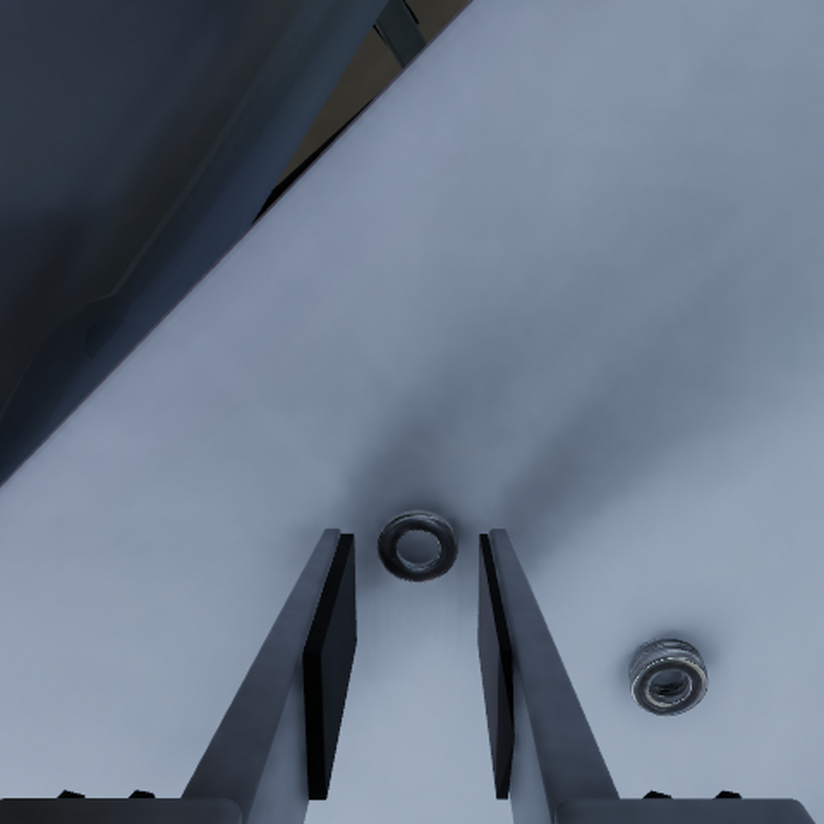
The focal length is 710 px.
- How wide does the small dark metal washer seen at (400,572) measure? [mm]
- roughly 19 millimeters
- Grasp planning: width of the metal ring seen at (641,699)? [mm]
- roughly 20 millimeters
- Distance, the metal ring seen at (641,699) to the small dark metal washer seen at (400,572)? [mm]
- roughly 72 millimeters
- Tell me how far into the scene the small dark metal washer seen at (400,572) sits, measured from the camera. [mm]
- roughly 175 millimeters
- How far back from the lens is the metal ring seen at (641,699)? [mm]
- roughly 184 millimeters
